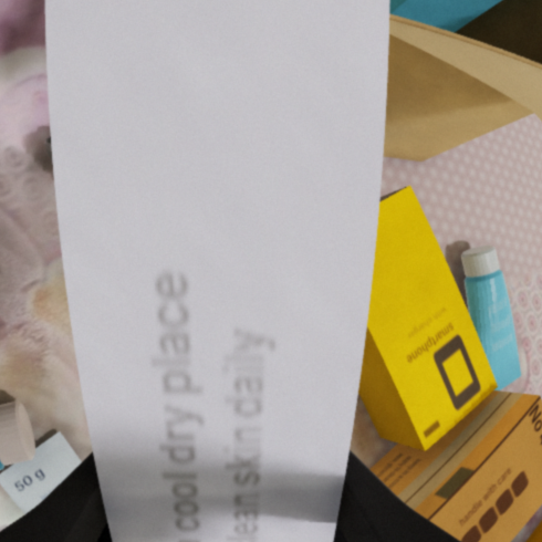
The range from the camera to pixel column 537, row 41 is 0.32 m.
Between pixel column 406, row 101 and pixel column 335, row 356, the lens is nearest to pixel column 335, row 356.
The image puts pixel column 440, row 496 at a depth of 0.32 m.
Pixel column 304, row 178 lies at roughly 0.06 m from the camera.
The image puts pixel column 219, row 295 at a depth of 0.07 m.
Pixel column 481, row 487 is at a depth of 0.33 m.
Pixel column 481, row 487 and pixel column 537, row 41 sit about 0.31 m from each other.
